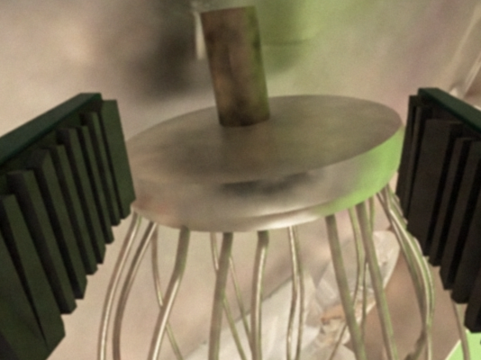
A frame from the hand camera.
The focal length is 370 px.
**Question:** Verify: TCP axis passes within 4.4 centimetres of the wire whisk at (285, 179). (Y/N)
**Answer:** Y.

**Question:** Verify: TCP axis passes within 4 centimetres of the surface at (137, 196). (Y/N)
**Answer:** N.

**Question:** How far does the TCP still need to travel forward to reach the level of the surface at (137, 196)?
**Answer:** 0.036 metres forward.

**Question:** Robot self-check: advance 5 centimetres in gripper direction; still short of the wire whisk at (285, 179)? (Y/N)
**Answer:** N.

